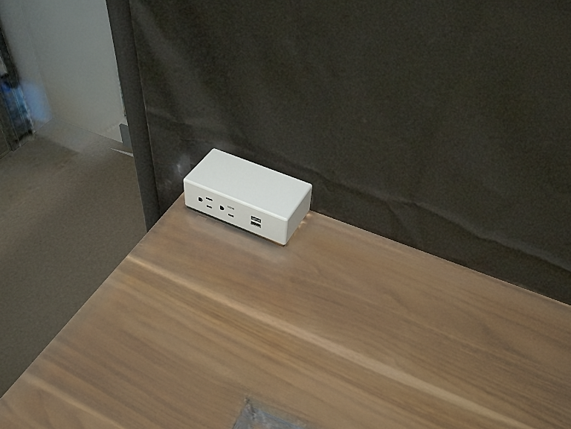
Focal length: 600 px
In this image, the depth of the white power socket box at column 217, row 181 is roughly 72.1 cm.
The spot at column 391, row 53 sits 56.7 cm from the camera.
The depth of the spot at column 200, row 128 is 76.0 cm.
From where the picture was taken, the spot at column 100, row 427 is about 55.5 cm away.
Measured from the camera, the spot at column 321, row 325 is 64.5 cm away.
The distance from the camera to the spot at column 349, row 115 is 63.9 cm.
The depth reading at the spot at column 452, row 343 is 63.6 cm.
